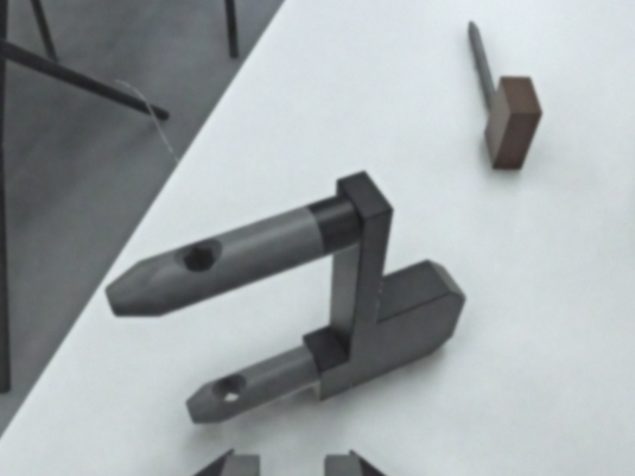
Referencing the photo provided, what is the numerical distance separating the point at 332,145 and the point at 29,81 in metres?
1.57

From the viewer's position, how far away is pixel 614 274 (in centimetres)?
16.1

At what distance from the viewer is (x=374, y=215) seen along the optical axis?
0.09 m

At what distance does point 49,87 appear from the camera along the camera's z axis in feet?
4.99

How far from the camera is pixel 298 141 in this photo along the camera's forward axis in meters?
0.20

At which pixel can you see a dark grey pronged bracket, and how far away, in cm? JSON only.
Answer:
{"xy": [363, 344], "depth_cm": 12.4}

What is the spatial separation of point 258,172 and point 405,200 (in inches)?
1.79

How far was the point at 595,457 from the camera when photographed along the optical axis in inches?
5.05

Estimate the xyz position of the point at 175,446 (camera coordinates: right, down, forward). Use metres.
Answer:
(-0.031, 0.046, 0.129)

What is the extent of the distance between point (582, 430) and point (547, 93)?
12.5 centimetres

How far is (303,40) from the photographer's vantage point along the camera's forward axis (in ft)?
0.76

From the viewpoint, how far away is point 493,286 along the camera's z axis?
158 mm

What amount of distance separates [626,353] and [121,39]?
1724mm

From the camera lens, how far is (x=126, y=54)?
161.5cm

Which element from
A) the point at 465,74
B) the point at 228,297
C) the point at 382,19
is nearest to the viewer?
the point at 228,297

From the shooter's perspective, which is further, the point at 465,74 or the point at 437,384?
the point at 465,74

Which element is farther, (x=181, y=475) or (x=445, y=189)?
(x=445, y=189)

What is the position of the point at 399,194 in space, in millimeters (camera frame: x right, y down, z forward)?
(24, -13, 180)
